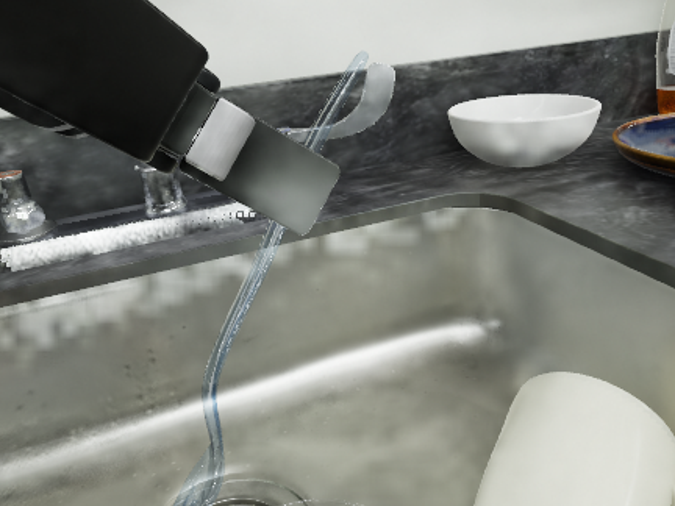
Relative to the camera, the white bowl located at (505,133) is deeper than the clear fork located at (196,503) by 11.6 in.
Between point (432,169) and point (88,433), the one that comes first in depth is point (88,433).
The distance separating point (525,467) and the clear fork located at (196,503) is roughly 6.9 in.
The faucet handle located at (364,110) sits 17.2 in from the camera.
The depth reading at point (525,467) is 10.4 in.
